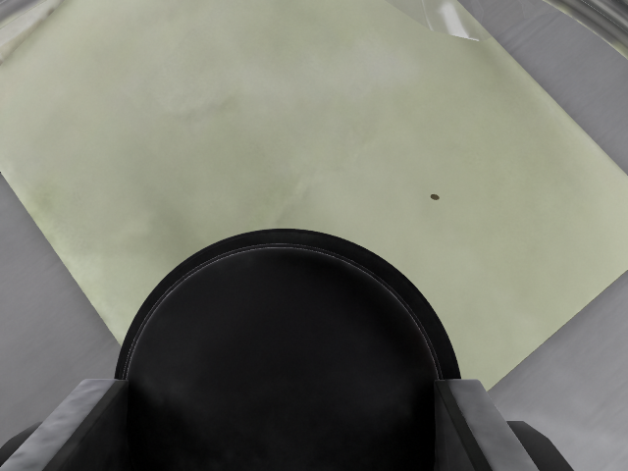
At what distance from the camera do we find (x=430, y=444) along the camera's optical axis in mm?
84

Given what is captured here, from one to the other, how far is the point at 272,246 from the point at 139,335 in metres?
0.023

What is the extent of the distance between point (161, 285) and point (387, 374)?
4.5cm

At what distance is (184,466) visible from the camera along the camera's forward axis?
8.0cm

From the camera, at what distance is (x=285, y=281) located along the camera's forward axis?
0.087 metres

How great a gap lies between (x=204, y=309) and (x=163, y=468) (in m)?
0.022

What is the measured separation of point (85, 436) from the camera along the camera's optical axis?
0.229 ft

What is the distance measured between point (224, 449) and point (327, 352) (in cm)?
1.8

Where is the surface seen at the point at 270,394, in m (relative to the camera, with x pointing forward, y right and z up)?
(0.081, -0.006, -0.021)

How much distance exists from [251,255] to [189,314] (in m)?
0.012

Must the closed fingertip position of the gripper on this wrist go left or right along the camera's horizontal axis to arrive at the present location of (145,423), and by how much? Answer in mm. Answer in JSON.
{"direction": "left", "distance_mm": 18}

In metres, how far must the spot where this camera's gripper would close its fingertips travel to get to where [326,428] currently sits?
0.016

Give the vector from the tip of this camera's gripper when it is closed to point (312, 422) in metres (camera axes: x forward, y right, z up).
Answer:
(-0.014, 0.004, 0.005)

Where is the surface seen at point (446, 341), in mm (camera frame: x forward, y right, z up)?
(105, 23, -18)

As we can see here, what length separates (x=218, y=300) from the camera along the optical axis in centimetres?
8.6

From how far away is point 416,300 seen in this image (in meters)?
0.107

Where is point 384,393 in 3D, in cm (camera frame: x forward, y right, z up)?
(8.2, 0.9, -2.1)

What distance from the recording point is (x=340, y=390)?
0.081 metres

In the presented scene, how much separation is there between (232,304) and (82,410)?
2.3cm

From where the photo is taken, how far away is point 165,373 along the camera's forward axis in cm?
8.3

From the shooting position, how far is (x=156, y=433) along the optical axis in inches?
3.23
